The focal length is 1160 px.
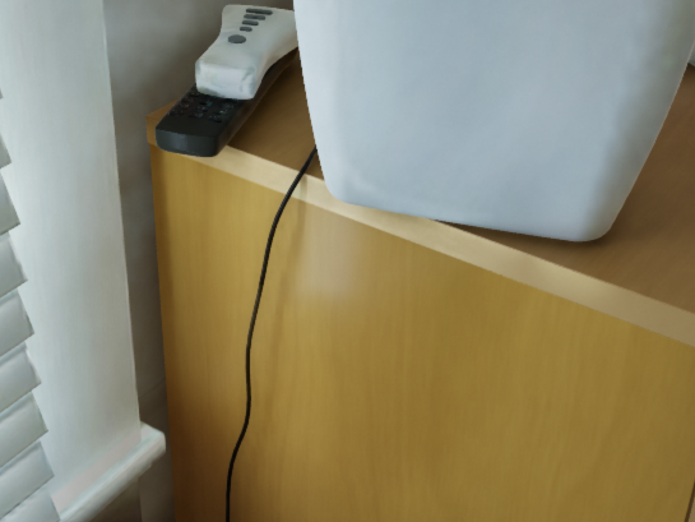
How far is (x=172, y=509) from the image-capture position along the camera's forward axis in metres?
1.166

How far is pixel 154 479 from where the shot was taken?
111.7 centimetres

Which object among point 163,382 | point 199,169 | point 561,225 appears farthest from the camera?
point 163,382

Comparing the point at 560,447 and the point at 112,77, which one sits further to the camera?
the point at 112,77

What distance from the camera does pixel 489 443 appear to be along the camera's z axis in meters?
0.826

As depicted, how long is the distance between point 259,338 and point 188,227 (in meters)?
0.104

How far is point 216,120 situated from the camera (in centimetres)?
81.8

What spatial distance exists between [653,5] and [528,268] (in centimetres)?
18.8

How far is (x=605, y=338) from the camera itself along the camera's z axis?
72.7 cm

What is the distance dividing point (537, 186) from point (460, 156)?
0.050 m

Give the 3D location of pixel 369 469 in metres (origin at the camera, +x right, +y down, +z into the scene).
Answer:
(0.017, 0.162, 0.913)

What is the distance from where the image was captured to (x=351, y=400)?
88.9 centimetres

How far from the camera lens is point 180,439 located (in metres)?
1.045

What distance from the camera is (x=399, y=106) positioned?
70.0 cm

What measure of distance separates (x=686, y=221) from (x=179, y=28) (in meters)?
0.423

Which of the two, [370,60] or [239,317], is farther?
[239,317]

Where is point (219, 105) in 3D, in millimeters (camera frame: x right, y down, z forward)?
(-92, -113, 837)
